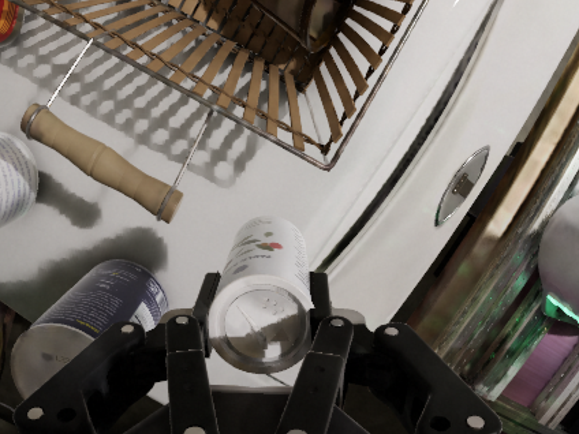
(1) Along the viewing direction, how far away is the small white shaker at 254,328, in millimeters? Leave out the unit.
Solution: 178
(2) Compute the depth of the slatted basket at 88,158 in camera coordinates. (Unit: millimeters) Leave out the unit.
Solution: 254
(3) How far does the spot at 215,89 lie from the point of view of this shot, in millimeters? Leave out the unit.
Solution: 296
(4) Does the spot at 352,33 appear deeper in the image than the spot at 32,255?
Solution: no
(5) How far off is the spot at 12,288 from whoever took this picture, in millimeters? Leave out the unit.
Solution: 416
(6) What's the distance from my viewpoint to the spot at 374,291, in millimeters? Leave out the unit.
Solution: 471
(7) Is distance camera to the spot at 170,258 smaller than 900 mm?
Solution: yes
